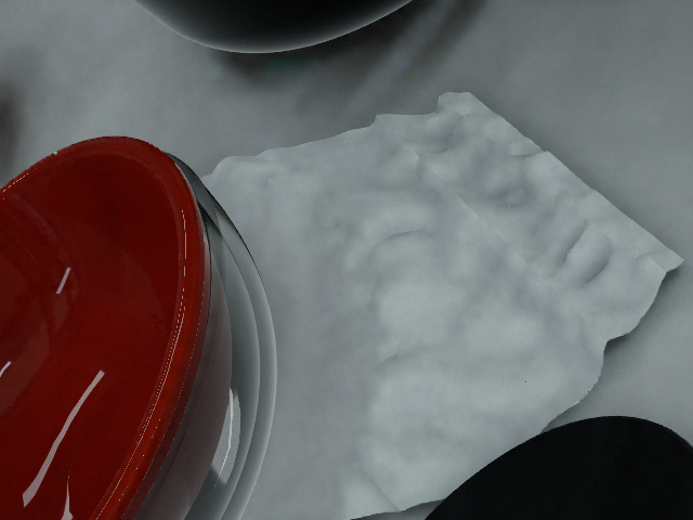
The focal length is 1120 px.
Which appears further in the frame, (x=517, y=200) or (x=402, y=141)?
(x=402, y=141)

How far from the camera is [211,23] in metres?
0.39

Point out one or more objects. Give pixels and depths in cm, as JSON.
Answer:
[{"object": "clear bowl", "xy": [220, 438], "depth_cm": 27.1}]

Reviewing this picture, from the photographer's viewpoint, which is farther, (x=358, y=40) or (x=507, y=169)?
(x=358, y=40)

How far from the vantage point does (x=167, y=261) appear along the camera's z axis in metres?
0.35

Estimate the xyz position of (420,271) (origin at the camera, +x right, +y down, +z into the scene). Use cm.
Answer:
(2.0, 0.3, 30.7)

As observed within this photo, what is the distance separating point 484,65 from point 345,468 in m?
0.14

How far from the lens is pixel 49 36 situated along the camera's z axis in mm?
583

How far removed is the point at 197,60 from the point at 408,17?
0.386ft

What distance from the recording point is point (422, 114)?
0.35 m

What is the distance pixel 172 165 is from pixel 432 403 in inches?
3.75

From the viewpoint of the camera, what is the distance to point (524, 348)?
28.1 centimetres

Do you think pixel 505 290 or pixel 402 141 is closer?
pixel 505 290

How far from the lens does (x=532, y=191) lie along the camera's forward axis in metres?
0.30

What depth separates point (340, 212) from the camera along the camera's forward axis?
1.098 feet

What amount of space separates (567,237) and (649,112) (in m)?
0.04

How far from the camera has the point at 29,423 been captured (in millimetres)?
375

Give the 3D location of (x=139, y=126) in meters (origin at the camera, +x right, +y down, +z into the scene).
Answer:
(-0.087, -0.056, 0.474)
